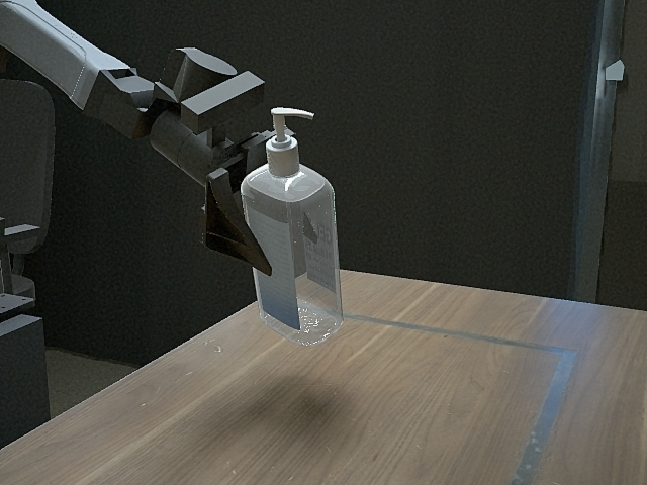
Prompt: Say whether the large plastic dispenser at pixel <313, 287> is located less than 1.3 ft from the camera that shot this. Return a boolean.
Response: False

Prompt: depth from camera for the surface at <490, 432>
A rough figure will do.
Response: Around 3 ft.

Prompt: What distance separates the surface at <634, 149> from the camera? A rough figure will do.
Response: Around 8 ft.

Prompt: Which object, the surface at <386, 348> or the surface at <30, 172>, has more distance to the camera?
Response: The surface at <30, 172>.

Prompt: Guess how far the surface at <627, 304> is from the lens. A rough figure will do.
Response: Around 8 ft.

